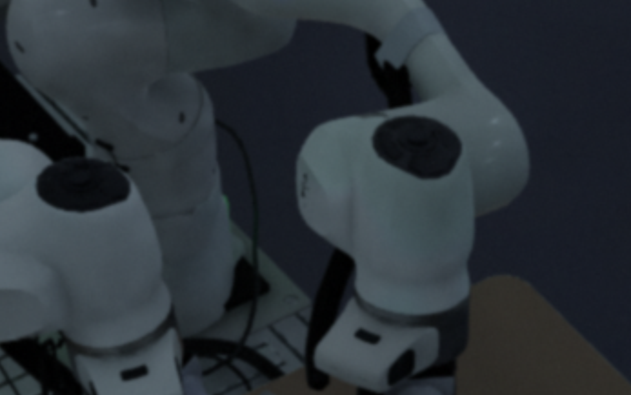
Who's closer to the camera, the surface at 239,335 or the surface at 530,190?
The surface at 239,335 sits closer.

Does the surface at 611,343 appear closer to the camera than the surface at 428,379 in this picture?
no

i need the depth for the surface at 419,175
About 4.07m from the camera.

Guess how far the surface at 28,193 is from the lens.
The depth is 4.09m.

